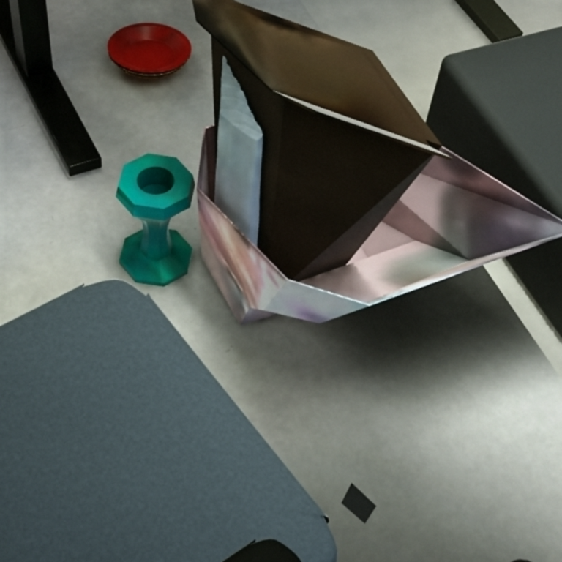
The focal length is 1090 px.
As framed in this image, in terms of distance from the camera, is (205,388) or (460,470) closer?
(205,388)

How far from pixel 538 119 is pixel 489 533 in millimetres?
754

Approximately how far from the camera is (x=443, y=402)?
1877mm

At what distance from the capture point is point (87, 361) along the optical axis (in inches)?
51.01

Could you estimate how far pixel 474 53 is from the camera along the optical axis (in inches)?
81.90

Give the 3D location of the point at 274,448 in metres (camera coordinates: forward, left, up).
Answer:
(1.795, 0.011, -0.276)

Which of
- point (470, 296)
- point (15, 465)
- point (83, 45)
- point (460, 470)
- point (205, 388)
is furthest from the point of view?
point (83, 45)

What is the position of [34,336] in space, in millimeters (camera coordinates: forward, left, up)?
(1314, 299, -67)

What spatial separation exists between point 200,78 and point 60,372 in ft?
3.833

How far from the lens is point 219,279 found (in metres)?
1.941

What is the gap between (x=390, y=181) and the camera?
62.65 inches

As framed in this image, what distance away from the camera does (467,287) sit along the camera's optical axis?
80.16 inches

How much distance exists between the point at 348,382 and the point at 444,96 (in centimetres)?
60.9

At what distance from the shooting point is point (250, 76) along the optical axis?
162.8 centimetres

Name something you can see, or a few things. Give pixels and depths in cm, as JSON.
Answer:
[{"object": "teal spool-shaped stand", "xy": [154, 256], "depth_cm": 196.8}, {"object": "red plate", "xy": [149, 37], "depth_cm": 234.7}, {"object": "pale blue-grey slab", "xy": [234, 175], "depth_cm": 175.0}]

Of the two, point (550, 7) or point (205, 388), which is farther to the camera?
point (550, 7)

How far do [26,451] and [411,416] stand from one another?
0.817m

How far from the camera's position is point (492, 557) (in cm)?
171.2
